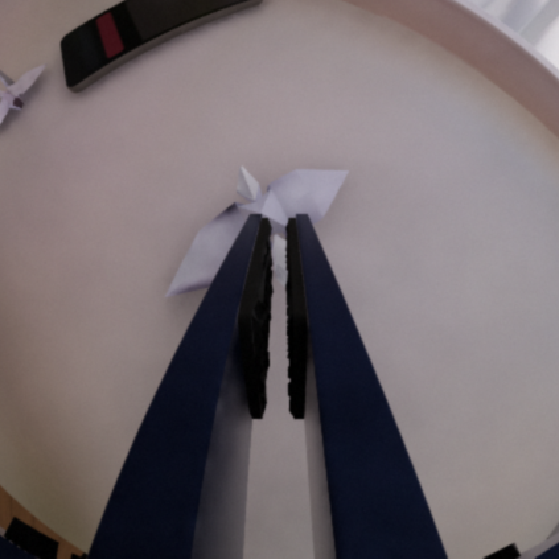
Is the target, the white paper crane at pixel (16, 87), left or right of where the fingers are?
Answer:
left
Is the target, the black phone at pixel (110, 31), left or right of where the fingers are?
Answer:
left
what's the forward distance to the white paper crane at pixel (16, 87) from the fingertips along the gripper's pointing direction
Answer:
approx. 8.7 cm
